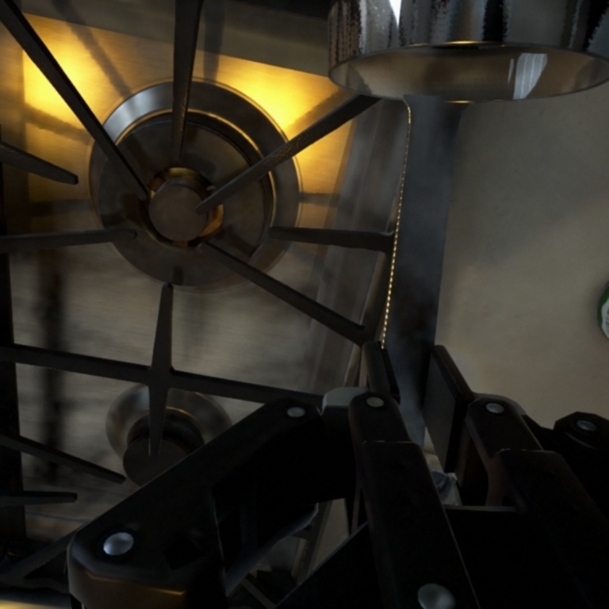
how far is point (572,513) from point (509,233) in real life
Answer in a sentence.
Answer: Going straight from point (509,233) to point (572,513) covers 31.4 cm.
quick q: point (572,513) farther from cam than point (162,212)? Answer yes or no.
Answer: no
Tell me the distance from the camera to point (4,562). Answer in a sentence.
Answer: Seen from the camera, point (4,562) lies at a depth of 48.6 cm.
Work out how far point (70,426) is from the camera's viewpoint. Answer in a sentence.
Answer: The depth of point (70,426) is 49.6 cm.
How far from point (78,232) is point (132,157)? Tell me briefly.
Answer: Straight-line distance, point (132,157) to point (78,232): 6.0 cm.
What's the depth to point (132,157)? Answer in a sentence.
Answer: The distance between the camera and point (132,157) comes out to 34.3 cm.
